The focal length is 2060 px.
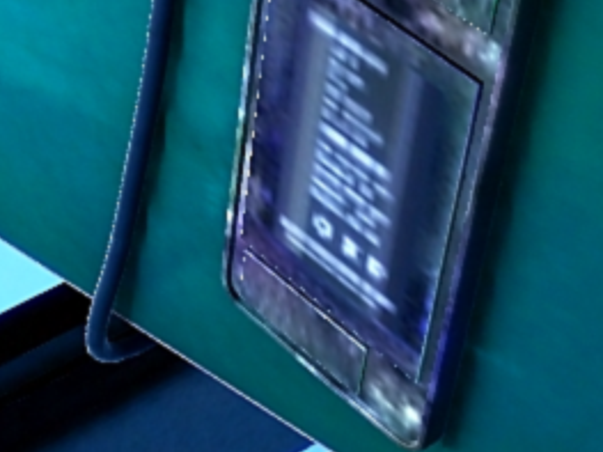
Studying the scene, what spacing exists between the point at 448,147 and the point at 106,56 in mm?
132

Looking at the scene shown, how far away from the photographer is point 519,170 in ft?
1.400

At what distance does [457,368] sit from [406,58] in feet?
0.253

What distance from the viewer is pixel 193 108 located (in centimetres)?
50.7

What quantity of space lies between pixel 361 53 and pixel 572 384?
3.26 inches

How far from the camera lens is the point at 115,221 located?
54.5 centimetres

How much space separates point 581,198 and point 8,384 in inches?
25.56

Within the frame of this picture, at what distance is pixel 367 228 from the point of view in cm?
45.9

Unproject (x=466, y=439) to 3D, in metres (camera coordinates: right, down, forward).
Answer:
(0.038, 0.049, 0.476)

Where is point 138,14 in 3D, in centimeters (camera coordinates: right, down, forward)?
(-4.0, -5.2, 51.0)

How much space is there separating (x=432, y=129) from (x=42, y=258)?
199 mm

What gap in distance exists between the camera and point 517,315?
0.445 metres

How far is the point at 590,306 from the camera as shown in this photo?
0.427 metres

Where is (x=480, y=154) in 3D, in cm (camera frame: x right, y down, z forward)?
(3.6, -1.4, 42.1)

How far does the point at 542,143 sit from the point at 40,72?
184 millimetres

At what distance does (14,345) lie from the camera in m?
1.066

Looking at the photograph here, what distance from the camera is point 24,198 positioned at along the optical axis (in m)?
0.592

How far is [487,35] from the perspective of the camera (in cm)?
40.8
